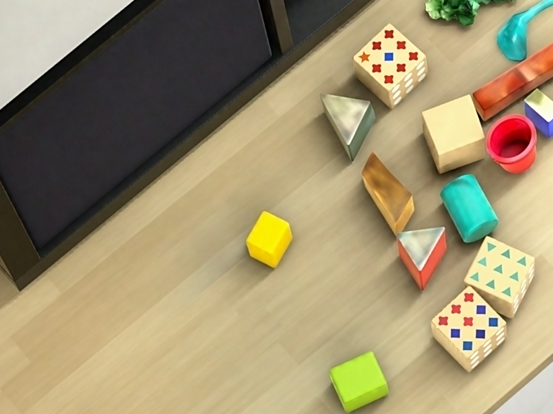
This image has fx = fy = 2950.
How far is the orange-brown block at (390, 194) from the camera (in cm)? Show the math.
Physical size ≈ 8.0 cm
Opposite edges: (368, 158), (407, 221)
Apparent size = √((407 - 368)² + (221 - 158)²) = 74 px
Depth = focal length × physical size / apparent size = 2950 × 8.0 / 74 = 318.9 cm
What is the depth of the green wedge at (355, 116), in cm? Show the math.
Physical size ≈ 4.7 cm
Opposite edges: (334, 128), (372, 107)
Apparent size = √((372 - 334)² + (128 - 107)²) = 43 px
Depth = focal length × physical size / apparent size = 2950 × 4.7 / 43 = 322.4 cm
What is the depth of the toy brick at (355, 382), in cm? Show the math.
Physical size ≈ 5.1 cm
Opposite edges: (336, 392), (381, 371)
Apparent size = √((381 - 336)² + (392 - 371)²) = 50 px
Depth = focal length × physical size / apparent size = 2950 × 5.1 / 50 = 300.9 cm
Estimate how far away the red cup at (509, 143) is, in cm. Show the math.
Physical size ≈ 5.2 cm
Opposite edges: (486, 143), (535, 143)
Apparent size = 535 - 486 = 49 px
Depth = focal length × physical size / apparent size = 2950 × 5.2 / 49 = 313.1 cm
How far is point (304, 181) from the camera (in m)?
3.183
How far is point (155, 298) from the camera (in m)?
3.145
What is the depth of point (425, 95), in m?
3.210
